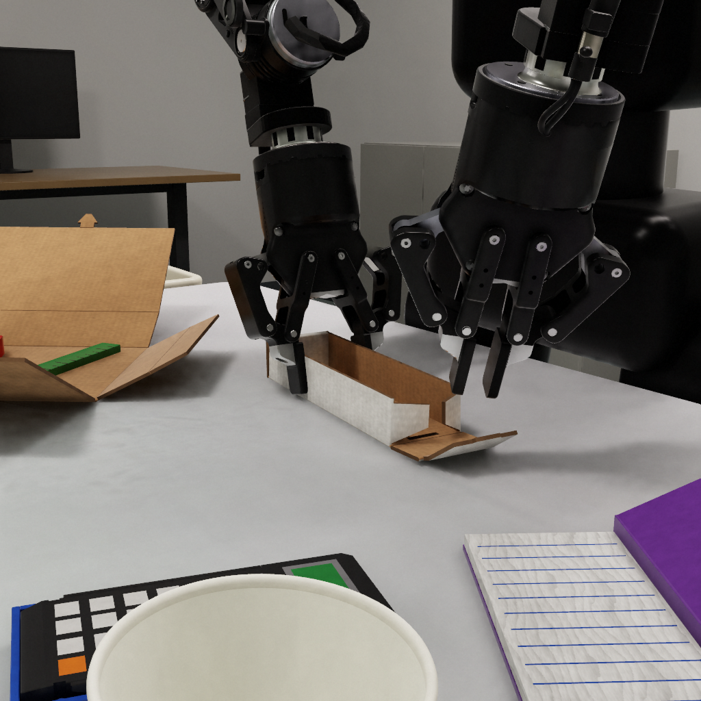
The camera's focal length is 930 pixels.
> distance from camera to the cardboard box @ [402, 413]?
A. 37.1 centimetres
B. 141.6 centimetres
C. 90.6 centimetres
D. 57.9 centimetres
D
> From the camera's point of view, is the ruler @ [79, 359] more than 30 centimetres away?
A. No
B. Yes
B
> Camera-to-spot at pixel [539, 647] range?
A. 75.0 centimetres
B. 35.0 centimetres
B
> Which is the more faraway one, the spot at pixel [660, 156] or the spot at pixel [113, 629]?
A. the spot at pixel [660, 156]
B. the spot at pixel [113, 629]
A
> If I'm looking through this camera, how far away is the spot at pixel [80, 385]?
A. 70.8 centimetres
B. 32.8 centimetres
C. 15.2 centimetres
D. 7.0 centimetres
A
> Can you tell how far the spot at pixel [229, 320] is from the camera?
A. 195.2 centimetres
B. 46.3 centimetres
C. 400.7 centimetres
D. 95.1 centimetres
D
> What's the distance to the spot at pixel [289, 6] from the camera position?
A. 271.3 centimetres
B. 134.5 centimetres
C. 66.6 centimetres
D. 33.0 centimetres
C
